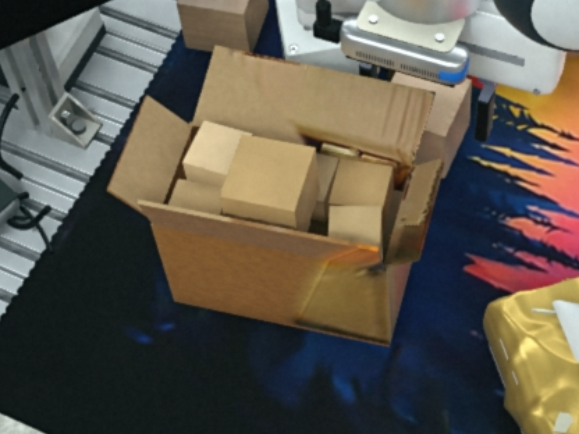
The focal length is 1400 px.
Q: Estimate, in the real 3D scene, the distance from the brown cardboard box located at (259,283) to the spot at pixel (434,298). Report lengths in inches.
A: around 5.5 inches
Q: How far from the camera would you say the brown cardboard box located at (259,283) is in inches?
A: around 39.6 inches
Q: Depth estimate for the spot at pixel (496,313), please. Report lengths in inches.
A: around 39.0 inches
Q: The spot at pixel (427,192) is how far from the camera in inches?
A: around 37.5 inches
